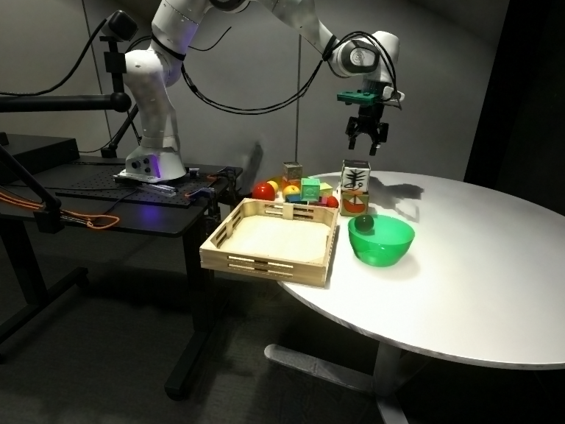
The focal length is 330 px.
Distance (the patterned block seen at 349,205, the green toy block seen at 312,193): 12 centimetres.
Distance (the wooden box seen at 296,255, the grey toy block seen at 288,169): 39 centimetres.
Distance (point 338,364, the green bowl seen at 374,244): 91 centimetres.
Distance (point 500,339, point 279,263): 42 centimetres.
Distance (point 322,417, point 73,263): 172 centimetres.
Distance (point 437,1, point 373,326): 168 centimetres.
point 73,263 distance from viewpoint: 203 centimetres.
